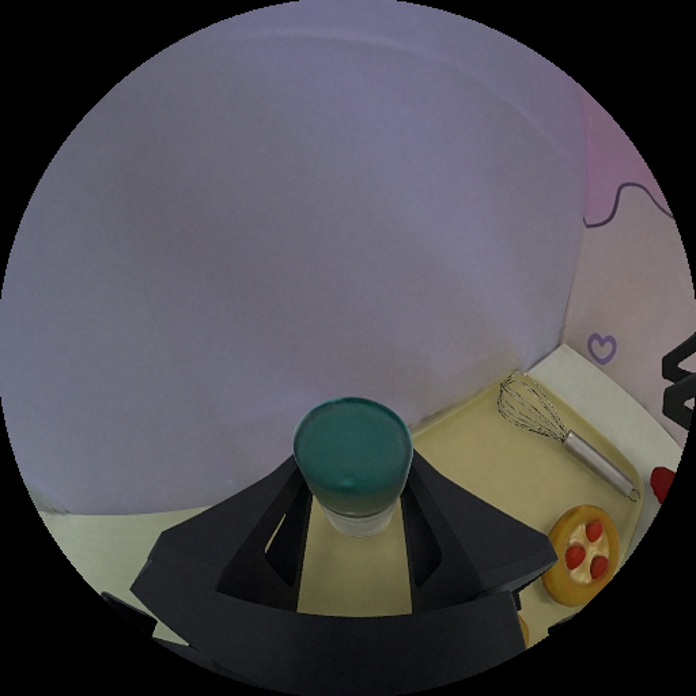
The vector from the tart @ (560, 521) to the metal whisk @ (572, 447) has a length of 7.6 cm.
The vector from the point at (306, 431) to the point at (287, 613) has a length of 5.3 cm.
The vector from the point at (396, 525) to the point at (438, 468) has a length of 5.4 cm.
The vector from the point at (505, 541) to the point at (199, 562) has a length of 5.8 cm.
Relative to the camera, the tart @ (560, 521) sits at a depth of 8.0 cm.
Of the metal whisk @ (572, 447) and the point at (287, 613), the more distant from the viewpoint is the metal whisk @ (572, 447).
